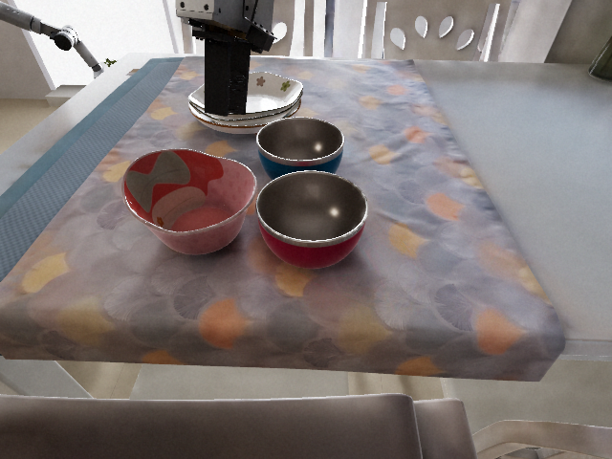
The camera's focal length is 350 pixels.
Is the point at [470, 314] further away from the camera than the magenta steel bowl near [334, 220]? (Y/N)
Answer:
N
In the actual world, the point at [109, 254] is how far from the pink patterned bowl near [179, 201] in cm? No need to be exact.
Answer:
The segment joining the point at [109, 254] and the pink patterned bowl near [179, 201] has a length of 10 centimetres.
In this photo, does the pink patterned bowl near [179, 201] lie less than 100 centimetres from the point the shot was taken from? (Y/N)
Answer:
Y
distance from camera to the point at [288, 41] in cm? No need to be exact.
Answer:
From where the picture was taken, the point at [288, 41] is about 101 centimetres away.
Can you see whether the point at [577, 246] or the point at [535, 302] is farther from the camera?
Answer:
Seen from the camera, of the point at [577, 246] and the point at [535, 302] the further one is the point at [577, 246].
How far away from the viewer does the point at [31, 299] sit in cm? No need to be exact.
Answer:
The point at [31, 299] has a depth from the camera of 35 centimetres.
